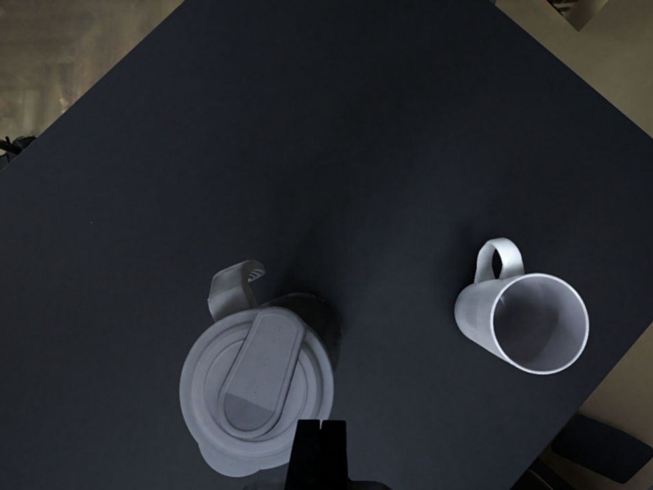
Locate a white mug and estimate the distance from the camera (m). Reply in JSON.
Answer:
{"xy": [488, 314], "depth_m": 0.324}

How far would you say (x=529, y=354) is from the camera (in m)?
0.358

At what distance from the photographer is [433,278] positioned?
1.465 ft

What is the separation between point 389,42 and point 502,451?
0.508 meters

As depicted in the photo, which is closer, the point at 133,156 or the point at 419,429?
the point at 419,429

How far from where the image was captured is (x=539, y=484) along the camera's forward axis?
80.5 cm

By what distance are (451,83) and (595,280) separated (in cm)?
29.5

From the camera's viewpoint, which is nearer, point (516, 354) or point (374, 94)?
point (516, 354)

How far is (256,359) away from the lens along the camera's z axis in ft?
0.692

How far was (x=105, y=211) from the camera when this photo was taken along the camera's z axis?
18.47 inches

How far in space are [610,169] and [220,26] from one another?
519 millimetres

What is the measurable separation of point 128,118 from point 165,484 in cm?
43.3

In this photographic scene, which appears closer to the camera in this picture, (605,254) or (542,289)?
(542,289)

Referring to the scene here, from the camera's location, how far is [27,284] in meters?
0.463

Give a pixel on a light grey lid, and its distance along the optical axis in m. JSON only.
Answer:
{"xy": [257, 398], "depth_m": 0.208}

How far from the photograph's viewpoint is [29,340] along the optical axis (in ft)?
1.494

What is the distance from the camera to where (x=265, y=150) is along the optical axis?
0.471 m

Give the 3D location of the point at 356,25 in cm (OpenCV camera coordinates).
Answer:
(3.9, -28.0, 48.4)

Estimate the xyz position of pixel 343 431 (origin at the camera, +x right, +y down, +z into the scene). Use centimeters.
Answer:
(0.5, 5.6, 11.5)
